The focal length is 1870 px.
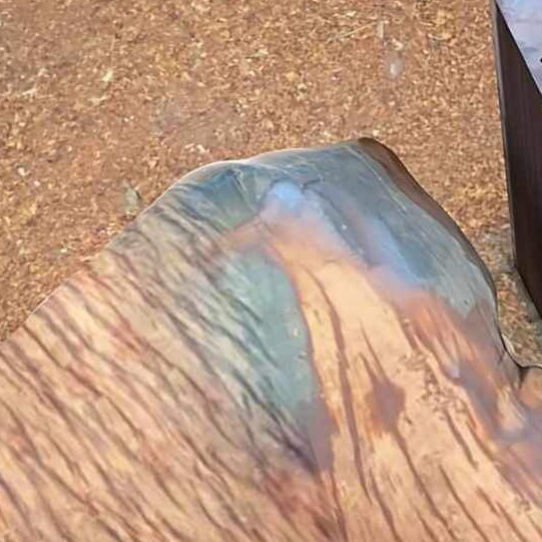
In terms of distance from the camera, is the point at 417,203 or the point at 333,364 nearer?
the point at 333,364

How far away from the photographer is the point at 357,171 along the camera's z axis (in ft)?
2.69

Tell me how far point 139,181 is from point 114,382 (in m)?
0.29

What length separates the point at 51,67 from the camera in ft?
3.52

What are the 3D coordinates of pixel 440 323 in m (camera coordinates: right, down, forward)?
(0.069, 0.021, 0.760)

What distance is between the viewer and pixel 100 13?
1.08m

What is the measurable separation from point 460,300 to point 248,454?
0.371 ft

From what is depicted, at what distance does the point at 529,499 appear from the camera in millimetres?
718

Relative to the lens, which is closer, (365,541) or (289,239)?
(365,541)

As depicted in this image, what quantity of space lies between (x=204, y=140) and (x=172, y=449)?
1.045 ft

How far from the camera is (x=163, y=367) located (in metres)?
0.75

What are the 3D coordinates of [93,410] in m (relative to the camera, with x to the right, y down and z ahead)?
(-0.070, 0.055, 0.744)

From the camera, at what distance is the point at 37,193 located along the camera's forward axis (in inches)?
40.18

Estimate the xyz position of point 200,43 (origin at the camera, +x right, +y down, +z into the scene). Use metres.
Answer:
(-0.040, -0.129, 1.062)

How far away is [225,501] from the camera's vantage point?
2.367ft

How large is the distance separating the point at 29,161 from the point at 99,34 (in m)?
0.09

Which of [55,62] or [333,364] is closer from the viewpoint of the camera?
[333,364]

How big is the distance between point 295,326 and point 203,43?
1.146 feet

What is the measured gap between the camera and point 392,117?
3.316ft

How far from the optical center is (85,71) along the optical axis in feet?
3.49

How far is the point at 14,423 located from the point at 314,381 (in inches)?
4.77

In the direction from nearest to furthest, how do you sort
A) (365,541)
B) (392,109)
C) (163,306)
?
(365,541), (163,306), (392,109)

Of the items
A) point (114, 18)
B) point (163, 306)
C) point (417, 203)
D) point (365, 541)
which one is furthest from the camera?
point (114, 18)
